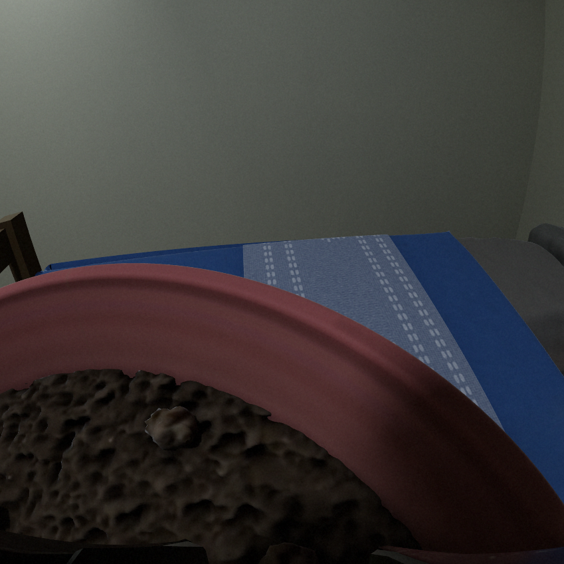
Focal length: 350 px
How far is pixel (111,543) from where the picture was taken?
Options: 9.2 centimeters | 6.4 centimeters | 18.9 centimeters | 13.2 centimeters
9.2 centimeters
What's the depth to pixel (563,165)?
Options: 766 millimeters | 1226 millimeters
1226 millimeters
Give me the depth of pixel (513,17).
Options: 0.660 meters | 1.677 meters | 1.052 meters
1.052 meters
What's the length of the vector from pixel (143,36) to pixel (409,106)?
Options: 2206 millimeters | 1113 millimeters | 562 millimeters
1113 millimeters
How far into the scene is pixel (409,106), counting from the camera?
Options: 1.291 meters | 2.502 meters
1.291 meters
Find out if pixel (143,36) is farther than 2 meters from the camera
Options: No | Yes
No
